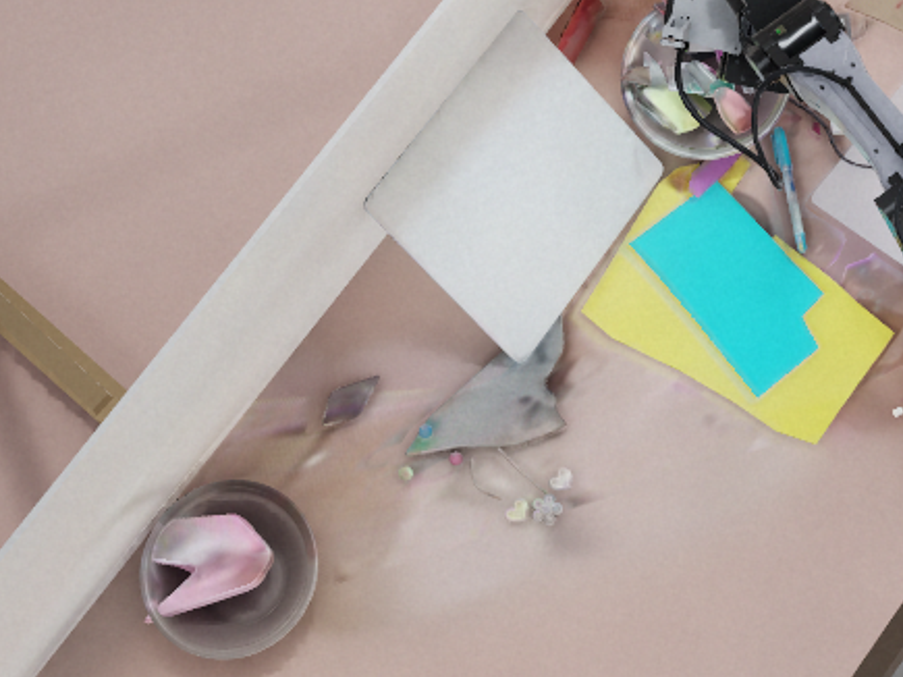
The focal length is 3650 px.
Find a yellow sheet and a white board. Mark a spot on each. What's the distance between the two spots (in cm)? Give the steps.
Yellow sheet: at (646, 316), depth ≈ 349.5 cm
White board: at (551, 179), depth ≈ 344.9 cm
Gap in the image plane ≈ 15.9 cm
Depth gap = 349.5 − 344.9 = 4.6 cm
Total distance = √(gap in the image plane² + depth gap²) = √(15.9² + 4.6²) = 16.6 cm
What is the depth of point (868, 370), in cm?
346.0
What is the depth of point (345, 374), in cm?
350.7
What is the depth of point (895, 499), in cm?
341.7
